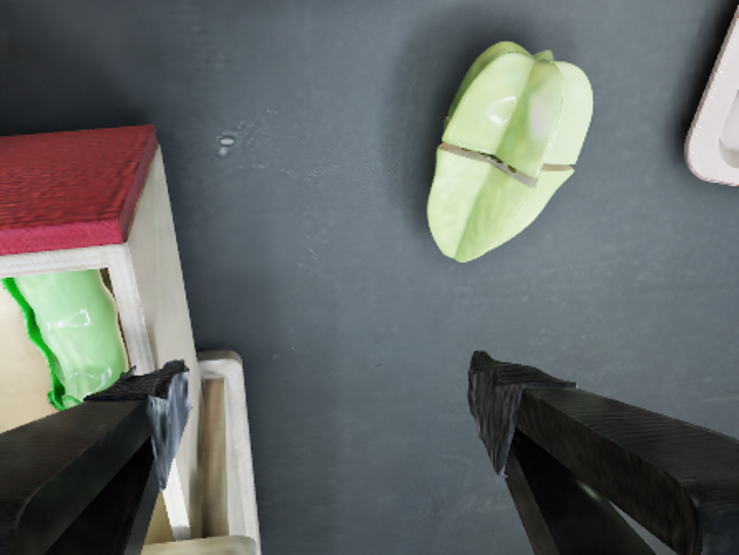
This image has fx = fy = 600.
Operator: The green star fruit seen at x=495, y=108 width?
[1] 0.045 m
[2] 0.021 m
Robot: [1]
